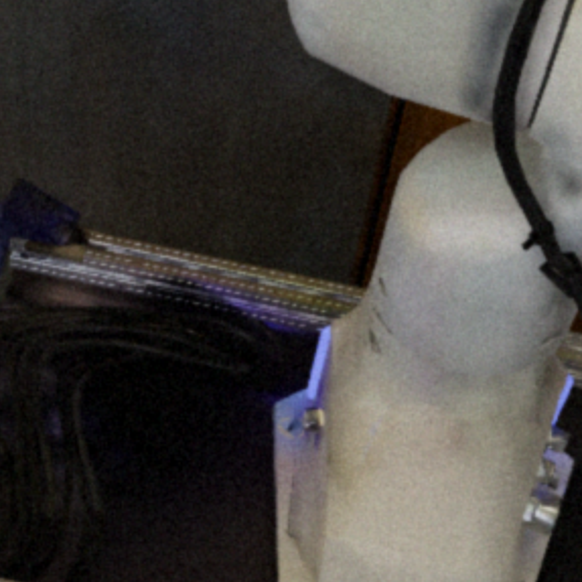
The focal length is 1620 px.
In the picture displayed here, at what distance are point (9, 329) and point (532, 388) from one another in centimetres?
33.3

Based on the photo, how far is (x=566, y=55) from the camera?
2.314 feet

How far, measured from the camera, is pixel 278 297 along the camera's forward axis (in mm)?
1034

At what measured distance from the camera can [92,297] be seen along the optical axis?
3.449 feet

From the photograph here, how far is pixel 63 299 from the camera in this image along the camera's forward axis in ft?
3.433

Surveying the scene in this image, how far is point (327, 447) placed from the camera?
0.916 meters

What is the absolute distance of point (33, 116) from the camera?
1.631 m

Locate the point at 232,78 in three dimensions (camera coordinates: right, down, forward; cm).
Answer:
(-5.4, -19.3, 149.8)

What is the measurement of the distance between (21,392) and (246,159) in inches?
24.14

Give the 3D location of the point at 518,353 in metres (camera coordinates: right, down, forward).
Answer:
(0.118, 0.033, 0.850)

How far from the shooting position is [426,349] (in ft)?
2.803

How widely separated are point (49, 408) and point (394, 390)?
23.1 cm

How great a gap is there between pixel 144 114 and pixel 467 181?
31.61 inches

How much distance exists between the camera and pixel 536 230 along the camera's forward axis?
0.756m

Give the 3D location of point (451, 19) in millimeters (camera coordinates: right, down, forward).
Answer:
(67, -114, 702)

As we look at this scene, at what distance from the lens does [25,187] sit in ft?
3.350
